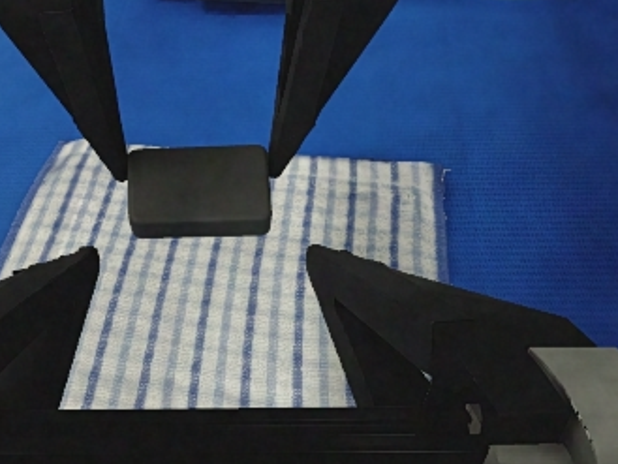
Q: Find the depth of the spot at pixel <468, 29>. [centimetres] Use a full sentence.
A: From the look of it, the spot at pixel <468, 29> is 49.4 cm from the camera.
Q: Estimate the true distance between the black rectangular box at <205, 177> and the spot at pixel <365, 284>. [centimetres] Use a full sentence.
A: The Euclidean distance from the black rectangular box at <205, 177> to the spot at pixel <365, 284> measures 8.9 cm.
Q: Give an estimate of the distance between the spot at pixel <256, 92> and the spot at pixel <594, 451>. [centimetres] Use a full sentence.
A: As the crow flies, the spot at pixel <256, 92> to the spot at pixel <594, 451> is 37.3 cm.
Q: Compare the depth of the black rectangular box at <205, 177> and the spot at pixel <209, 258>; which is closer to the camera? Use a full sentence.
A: Between the black rectangular box at <205, 177> and the spot at pixel <209, 258>, the one closer to the camera is the black rectangular box at <205, 177>.
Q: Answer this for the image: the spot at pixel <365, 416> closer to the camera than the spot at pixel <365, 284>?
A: Yes.
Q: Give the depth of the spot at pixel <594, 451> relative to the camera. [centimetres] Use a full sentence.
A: The spot at pixel <594, 451> lies at roughly 8.6 cm from the camera.
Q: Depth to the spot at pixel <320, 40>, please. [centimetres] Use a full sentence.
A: From the look of it, the spot at pixel <320, 40> is 16.6 cm from the camera.
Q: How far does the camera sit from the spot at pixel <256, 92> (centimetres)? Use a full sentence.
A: From the lens, the spot at pixel <256, 92> is about 41.9 cm away.
